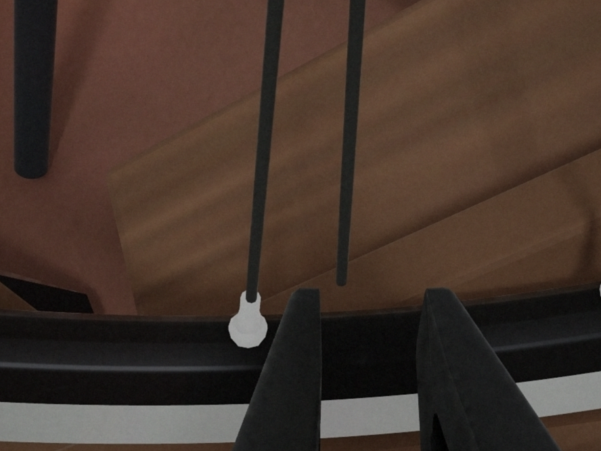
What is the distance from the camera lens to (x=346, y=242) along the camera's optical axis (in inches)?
4.89

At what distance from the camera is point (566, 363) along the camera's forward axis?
0.139 meters

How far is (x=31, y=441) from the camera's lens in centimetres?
14.2

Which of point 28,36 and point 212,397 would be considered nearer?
point 212,397

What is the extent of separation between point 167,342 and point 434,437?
0.059 m

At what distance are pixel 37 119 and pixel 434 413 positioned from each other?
0.646 m

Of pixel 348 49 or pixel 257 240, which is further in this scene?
pixel 257 240

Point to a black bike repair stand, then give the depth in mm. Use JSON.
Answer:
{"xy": [33, 112], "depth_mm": 671}

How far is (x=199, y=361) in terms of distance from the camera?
0.137m

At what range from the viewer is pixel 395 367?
0.456 feet

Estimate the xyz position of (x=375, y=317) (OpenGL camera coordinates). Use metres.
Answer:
(0.014, -0.017, -0.142)

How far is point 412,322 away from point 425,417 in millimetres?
44

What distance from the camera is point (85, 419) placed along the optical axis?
0.139 meters

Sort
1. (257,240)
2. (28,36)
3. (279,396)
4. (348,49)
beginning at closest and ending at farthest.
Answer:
(279,396) < (348,49) < (257,240) < (28,36)

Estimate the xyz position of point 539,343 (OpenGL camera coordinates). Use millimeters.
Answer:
(42, -21, -139)

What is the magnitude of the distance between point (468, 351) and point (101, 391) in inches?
2.96

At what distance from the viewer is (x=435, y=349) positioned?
90mm

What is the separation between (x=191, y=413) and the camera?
0.139 m
